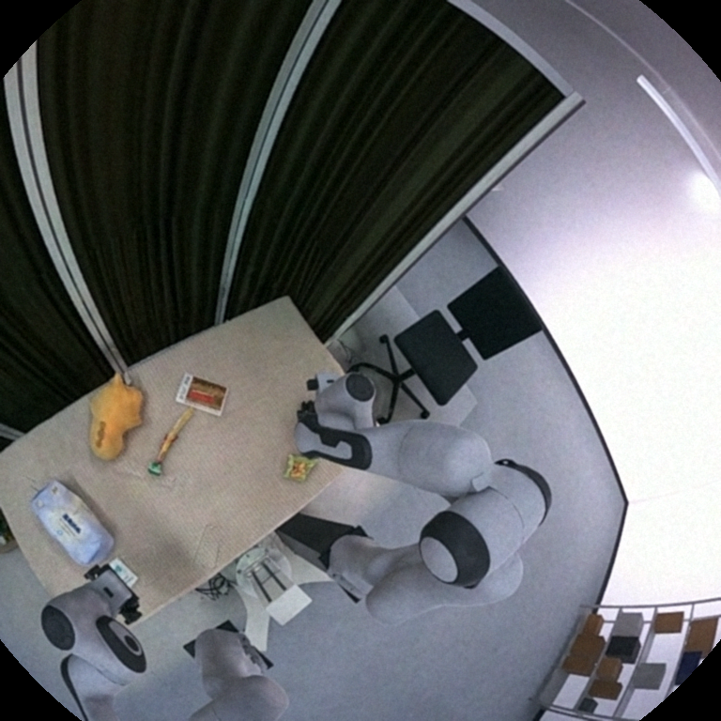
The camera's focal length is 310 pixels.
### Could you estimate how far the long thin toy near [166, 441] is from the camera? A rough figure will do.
28 in

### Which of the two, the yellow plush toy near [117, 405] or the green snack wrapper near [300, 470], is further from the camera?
the green snack wrapper

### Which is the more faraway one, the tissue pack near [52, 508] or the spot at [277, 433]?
the spot at [277, 433]

